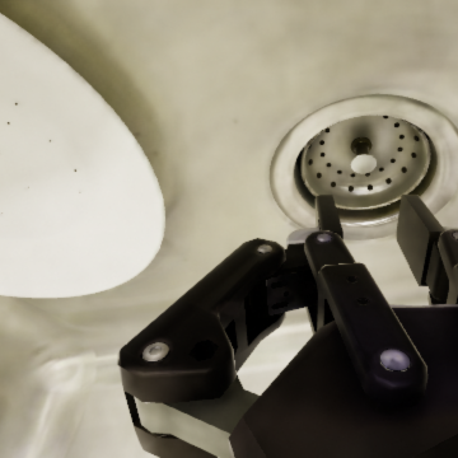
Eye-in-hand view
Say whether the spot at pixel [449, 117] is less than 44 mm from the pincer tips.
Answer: No.
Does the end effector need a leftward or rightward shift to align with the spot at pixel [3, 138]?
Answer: Left.
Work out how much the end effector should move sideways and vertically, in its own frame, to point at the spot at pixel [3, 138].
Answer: 181 mm to the left and 20 mm up.
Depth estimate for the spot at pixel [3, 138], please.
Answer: 212 mm.
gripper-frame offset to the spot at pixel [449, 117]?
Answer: 51 mm to the right, 29 mm up and 58 mm forward.
